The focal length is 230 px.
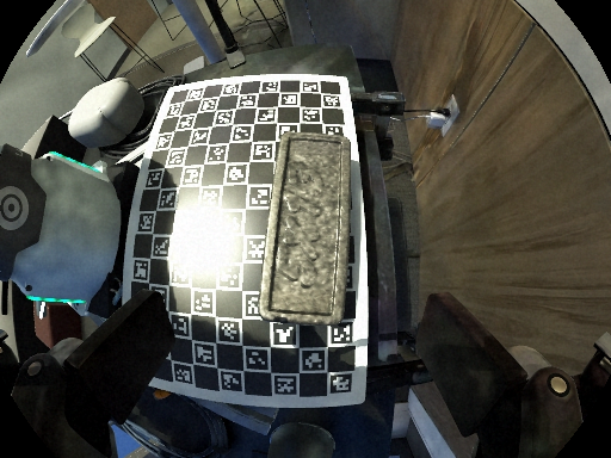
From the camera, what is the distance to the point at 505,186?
0.36m

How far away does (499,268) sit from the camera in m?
0.39

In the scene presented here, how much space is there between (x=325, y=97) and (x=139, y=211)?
0.20 meters

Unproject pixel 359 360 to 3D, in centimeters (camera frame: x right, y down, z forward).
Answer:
(3.9, 9.5, 14.6)

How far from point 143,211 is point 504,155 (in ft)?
2.02

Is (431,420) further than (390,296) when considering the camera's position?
Yes

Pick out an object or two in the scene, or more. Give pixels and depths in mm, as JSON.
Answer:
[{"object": "power outlet", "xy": [455, 115], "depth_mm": 542}, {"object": "rectangular block", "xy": [320, 234], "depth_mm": 139}, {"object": "white case", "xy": [104, 111], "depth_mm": 218}]

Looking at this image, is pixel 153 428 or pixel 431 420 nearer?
pixel 153 428

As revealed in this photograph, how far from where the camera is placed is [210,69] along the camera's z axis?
306mm

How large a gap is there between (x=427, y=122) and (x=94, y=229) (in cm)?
85.4

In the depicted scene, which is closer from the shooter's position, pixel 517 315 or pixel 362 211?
pixel 362 211

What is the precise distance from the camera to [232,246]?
0.535 ft

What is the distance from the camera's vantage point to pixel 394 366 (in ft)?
0.55

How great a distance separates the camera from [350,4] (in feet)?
2.66

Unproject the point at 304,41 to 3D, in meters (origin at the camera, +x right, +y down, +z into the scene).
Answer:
(-0.004, -1.149, 1.102)

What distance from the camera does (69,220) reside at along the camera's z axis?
0.13 meters

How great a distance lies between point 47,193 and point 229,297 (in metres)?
0.18

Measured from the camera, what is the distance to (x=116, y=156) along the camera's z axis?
11.26 inches
